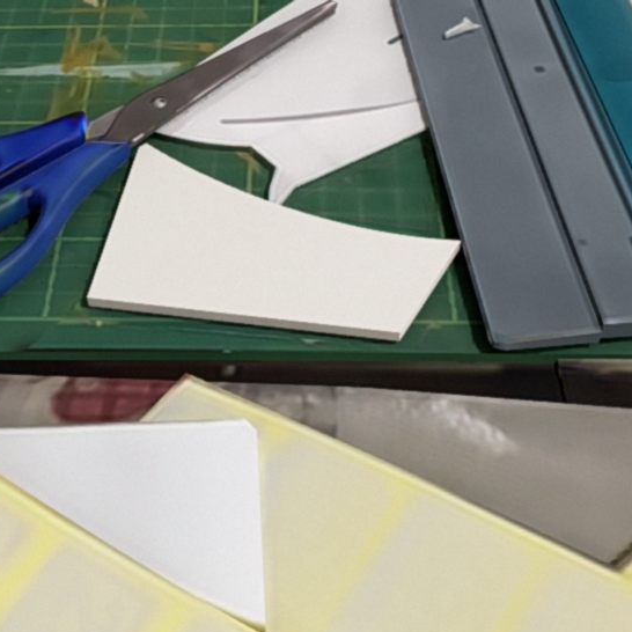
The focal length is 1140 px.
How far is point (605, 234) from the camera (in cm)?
28.0
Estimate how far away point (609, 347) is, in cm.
26.7
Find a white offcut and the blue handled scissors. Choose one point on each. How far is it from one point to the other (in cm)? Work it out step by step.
White offcut: pixel (267, 270), depth ≈ 28.2 cm
Blue handled scissors: pixel (52, 171), depth ≈ 30.3 cm
Gap across the image ≈ 6.2 cm
Depth gap = 30.3 - 28.2 = 2.1 cm
Distance = √(gap across the image² + depth gap²) = √(6.2² + 2.1²) = 6.5 cm
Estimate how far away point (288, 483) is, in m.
0.238
